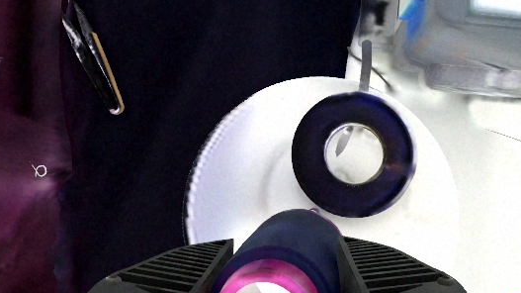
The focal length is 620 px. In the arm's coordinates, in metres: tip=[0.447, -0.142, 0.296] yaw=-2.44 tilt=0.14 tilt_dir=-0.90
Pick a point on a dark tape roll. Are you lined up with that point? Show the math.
Dark tape roll: at (338, 204)
Going straight down, the gripper lands at: (296, 214)
Error right in the picture ≈ 0.029 m
Error up in the picture ≈ 0.008 m
Picture right, in the arm's axes = (cos(yaw), sin(yaw)) = (cos(-2.44), sin(-2.44)) = (-0.764, -0.645)
Picture up, in the arm's axes = (-sin(yaw), cos(yaw)) = (0.645, -0.764)
Move = error right · picture right + error up · picture up = 0.029 · (-0.764, -0.645) + 0.008 · (0.645, -0.764) = (-0.017, -0.025) m
New position = tip + move = (0.447, -0.142) + (-0.017, -0.025) = (0.430, -0.167) m
Length of the move = √((-0.017)² + (-0.025)²) = 0.030 m
Lined up (within 0.02 m)? 0.030 ≥ 0.02, so no
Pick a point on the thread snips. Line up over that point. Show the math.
Thread snips: at (90, 69)
Going straight down, the gripper lands at: (296, 214)
Error right in the picture ≈ -0.178 m
Error up in the picture ≈ 0.116 m
Picture right, in the arm's axes = (cos(yaw), sin(yaw)) = (cos(-2.44), sin(-2.44)) = (-0.764, -0.645)
Picture up, in the arm's axes = (-sin(yaw), cos(yaw)) = (0.645, -0.764)
Move = error right · picture right + error up · picture up = -0.178 · (-0.764, -0.645) + 0.116 · (0.645, -0.764) = (0.211, 0.026) m
New position = tip + move = (0.447, -0.142) + (0.211, 0.026) = (0.658, -0.116) m
Length of the move = √(0.211² + 0.026²) = 0.213 m
Lined up already (within 0.02 m)? 0.213 ≥ 0.02, so no
